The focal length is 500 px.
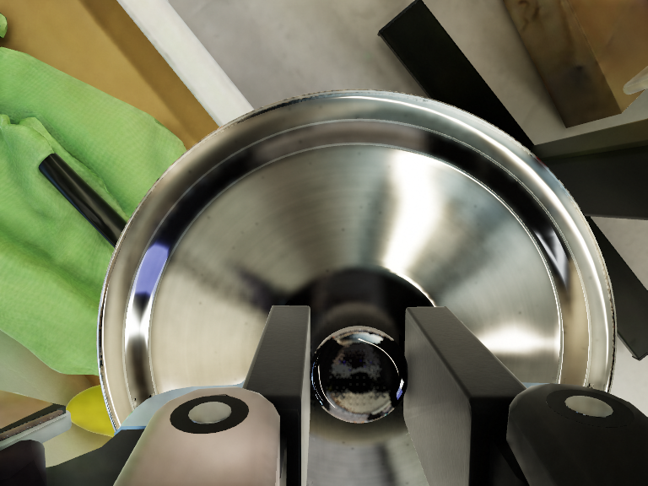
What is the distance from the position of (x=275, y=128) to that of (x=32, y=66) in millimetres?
209

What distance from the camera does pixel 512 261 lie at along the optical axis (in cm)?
9.4

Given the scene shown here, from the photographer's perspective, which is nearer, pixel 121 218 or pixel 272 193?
pixel 272 193

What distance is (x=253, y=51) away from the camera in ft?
2.333

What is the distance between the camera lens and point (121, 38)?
0.766 ft

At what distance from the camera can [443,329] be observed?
0.245 ft

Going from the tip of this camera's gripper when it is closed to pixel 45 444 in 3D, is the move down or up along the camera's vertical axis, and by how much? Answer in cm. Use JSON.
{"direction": "down", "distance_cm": 6.5}

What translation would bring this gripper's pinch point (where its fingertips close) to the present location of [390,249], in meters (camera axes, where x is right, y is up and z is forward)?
(0.006, 0.021, 0.002)

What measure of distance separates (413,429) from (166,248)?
0.179 feet

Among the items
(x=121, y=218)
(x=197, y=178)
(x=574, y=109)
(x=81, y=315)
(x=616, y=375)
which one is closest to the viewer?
(x=197, y=178)

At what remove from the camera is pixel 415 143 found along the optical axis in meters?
0.091

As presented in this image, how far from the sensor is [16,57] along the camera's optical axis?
0.233m

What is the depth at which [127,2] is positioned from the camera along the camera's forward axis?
169mm

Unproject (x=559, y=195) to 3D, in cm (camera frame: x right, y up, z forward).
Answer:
(4.3, 0.9, 9.0)

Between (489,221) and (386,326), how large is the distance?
0.027 metres

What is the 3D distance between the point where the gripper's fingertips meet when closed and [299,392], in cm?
3.8

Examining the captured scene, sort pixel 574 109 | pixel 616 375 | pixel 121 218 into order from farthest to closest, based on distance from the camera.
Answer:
pixel 616 375 > pixel 574 109 > pixel 121 218

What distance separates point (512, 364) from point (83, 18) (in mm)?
239

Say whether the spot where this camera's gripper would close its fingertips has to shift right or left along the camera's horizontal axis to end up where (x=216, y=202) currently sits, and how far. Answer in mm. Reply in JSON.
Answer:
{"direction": "left", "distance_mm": 26}

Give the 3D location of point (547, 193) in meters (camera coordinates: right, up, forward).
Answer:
(0.040, 0.009, 0.090)

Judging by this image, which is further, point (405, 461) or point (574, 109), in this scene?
point (574, 109)

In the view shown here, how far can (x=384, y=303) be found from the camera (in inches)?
3.65

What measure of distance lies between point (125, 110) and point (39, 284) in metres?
0.090

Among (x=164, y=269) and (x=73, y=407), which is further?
(x=73, y=407)

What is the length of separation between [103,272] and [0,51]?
0.367 feet

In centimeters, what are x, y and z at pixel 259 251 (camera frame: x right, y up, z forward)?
(-1.2, -0.2, 9.3)

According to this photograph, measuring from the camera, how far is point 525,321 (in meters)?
0.096
